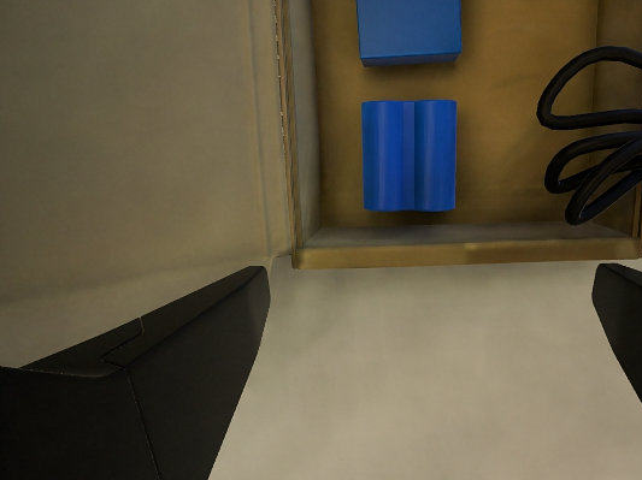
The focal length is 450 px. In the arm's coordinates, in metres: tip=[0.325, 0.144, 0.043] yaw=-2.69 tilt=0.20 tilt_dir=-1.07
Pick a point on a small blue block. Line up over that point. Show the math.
Small blue block: pixel (413, 149)
Where the gripper would land: (416, 222)
Offset right in the picture ~ -0.003 m
Offset up in the picture ~ 0.033 m
Picture right, in the arm's axes = (cos(yaw), sin(yaw)) = (cos(-2.69), sin(-2.69)) = (-0.900, -0.436)
Picture up, in the arm's axes = (-sin(yaw), cos(yaw)) = (0.436, -0.900)
Move = offset right * picture right + offset up * picture up = -0.003 * (-0.900, -0.436) + 0.033 * (0.436, -0.900) = (0.017, -0.028) m
New position = tip + move = (0.325, 0.144) + (0.017, -0.028) = (0.342, 0.116) m
Length of the move = sqrt(0.017**2 + (-0.028)**2) = 0.033 m
Lined up before the move (within 0.02 m)? 0.033 >= 0.02, so no
